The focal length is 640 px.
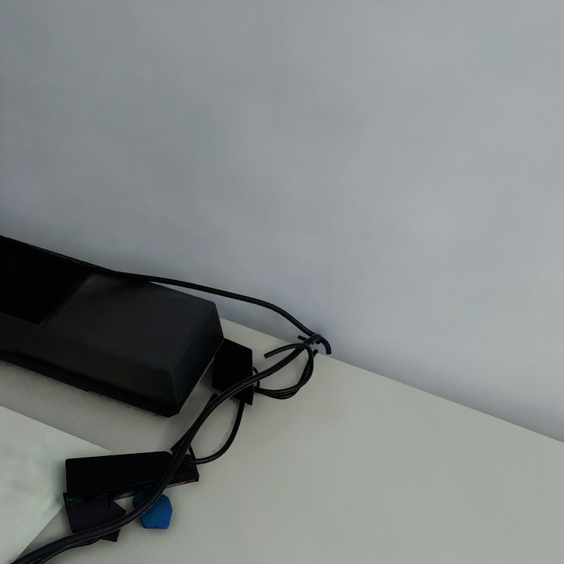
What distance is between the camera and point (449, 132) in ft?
1.775

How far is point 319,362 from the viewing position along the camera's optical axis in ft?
2.266

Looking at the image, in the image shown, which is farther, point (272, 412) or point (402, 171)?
point (272, 412)

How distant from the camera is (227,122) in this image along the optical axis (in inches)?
23.99

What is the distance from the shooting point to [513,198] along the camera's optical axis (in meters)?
0.552

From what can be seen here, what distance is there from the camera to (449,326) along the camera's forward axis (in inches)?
25.49

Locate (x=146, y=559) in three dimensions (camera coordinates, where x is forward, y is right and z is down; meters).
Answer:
(0.495, -0.104, 0.213)

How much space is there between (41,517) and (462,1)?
0.512 metres

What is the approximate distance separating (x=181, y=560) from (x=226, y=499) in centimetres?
6.4

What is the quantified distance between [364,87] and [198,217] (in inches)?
9.08

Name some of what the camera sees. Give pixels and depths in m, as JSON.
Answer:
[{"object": "black box", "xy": [134, 361], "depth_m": 0.592}]

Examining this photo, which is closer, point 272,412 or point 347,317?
point 272,412

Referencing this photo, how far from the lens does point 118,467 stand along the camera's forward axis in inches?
21.11

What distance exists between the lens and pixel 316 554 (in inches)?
20.40

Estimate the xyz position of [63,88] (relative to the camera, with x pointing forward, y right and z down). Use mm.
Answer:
(654, -222, -196)

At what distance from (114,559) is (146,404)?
0.141 metres

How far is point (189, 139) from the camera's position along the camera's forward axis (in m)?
0.635
